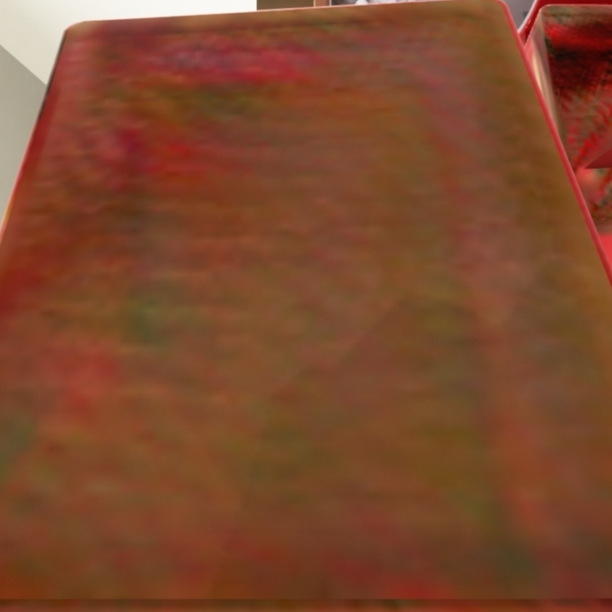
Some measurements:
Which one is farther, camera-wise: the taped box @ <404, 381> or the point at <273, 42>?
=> The point at <273, 42> is further.
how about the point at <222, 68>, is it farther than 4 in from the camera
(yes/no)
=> no
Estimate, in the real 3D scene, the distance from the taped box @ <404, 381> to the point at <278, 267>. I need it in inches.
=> Looks like 0.7 in.
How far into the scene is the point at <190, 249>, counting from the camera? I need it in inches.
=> Estimated at 2.0 in.
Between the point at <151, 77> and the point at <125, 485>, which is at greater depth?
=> The point at <151, 77> is farther.
